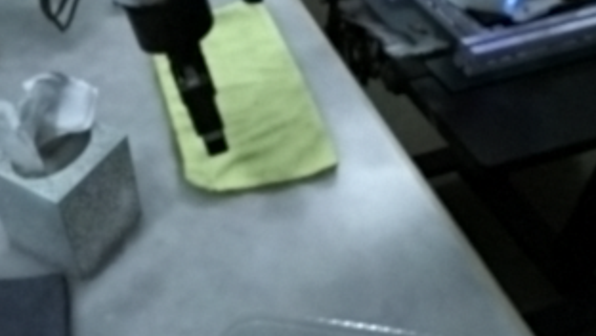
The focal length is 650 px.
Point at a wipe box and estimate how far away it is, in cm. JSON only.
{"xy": [56, 207], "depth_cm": 61.8}
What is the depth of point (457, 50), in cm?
98.5
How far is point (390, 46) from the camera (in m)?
0.94
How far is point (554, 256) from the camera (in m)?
1.42
